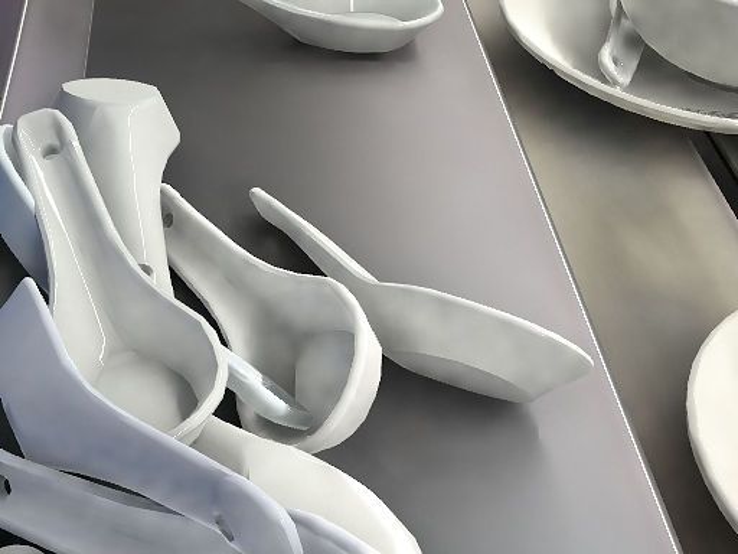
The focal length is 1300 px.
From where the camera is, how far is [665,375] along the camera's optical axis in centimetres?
38.1

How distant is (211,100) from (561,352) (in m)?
0.196

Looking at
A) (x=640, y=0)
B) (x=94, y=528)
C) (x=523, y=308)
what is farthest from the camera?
(x=640, y=0)

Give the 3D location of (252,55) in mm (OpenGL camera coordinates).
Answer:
(-42, 81, -474)

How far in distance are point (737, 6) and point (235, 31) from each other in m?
0.183

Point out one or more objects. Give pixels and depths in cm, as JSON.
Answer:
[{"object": "white spoon", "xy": [417, 336], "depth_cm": 30.7}]

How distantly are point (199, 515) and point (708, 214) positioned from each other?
0.891 feet

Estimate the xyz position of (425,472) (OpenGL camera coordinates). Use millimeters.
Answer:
(14, -46, -308)

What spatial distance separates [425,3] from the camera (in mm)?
486

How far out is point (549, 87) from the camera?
20.49 inches

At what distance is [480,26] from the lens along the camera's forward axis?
1.842 feet

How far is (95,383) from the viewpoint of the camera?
1.000 feet

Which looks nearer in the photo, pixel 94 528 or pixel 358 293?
pixel 94 528

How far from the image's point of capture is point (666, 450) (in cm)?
35.6

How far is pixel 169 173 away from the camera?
40.6 centimetres

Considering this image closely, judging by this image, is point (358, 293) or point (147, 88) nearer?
point (358, 293)

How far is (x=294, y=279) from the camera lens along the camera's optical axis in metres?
0.323

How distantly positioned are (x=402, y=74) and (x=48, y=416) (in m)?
0.242
